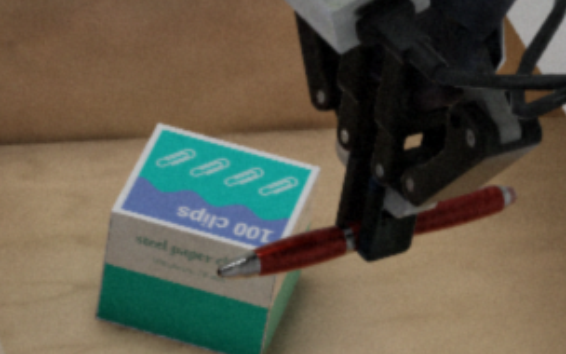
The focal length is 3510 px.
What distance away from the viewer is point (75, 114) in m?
1.590

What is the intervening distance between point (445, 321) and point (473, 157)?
30.4 cm

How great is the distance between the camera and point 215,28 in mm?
1585

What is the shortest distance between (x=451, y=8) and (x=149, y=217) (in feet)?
0.897

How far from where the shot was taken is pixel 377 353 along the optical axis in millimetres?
1506

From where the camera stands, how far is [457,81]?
1.120m

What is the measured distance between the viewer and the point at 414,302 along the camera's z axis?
153.9 centimetres

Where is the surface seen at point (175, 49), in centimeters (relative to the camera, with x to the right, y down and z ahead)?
(-4.8, -5.7, 158.5)

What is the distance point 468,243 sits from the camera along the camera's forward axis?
158.2 cm

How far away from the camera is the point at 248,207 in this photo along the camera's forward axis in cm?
147.8

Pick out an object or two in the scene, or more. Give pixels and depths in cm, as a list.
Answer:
- red pen [295,246]: 130.2 cm

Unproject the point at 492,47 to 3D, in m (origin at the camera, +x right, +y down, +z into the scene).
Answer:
(0.074, -0.046, 1.243)

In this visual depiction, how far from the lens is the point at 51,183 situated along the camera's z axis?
1571mm
